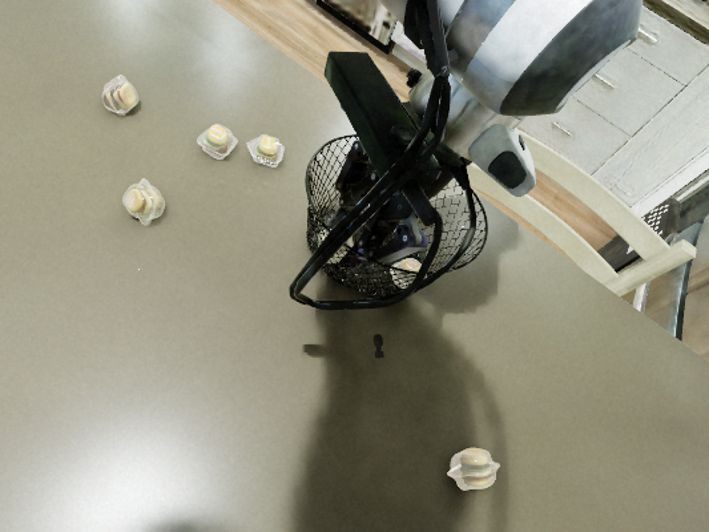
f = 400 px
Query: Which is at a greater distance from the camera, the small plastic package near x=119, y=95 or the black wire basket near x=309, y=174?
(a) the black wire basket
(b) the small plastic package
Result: (b) the small plastic package
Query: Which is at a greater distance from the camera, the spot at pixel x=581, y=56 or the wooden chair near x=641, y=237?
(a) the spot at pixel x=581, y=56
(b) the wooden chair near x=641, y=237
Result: (b) the wooden chair near x=641, y=237
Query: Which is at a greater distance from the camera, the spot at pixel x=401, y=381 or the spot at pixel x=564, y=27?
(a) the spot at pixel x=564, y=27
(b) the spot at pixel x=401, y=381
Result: (b) the spot at pixel x=401, y=381
